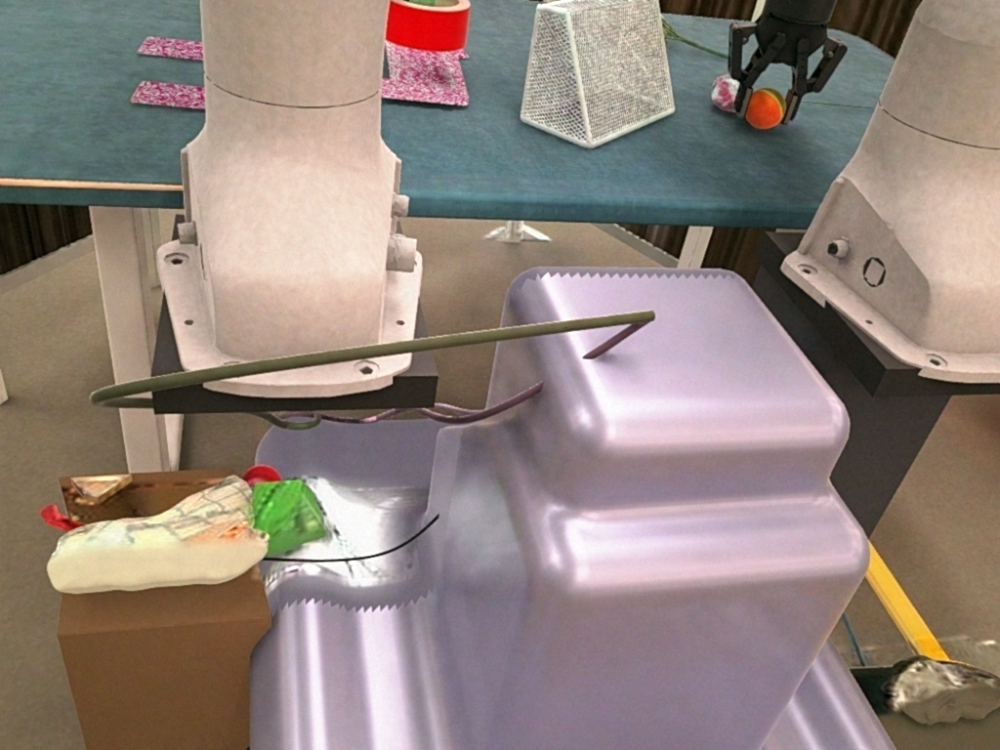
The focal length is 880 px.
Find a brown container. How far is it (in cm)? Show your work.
Pixel: (151, 606)
Edge pixels: (59, 617), (269, 607)
Size in pixels = √((269 - 59)² + (617 - 607)²) = 210 px
True size ≈ 18.1 cm
Distance = focal length · true size / size in pixels = 880 · 18.1 / 210 = 75.8 cm
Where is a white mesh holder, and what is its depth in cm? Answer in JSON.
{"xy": [562, 8], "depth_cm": 92.2}
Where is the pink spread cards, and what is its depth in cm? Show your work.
Pixel: (452, 64)
Edge pixels: (388, 59), (459, 64)
Size in pixels = √((459 - 388)² + (64 - 59)²) = 71 px
True size ≈ 8.8 cm
Distance = focal length · true size / size in pixels = 880 · 8.8 / 71 = 109.1 cm
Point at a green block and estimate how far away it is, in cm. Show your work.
Pixel: (277, 500)
Edge pixels: (273, 482), (297, 546)
Size in pixels = √((297 - 273)² + (546 - 482)²) = 68 px
True size ≈ 6.9 cm
Distance = focal length · true size / size in pixels = 880 · 6.9 / 68 = 89.3 cm
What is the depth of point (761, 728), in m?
0.705
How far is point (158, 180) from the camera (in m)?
0.759
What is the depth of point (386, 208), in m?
0.567
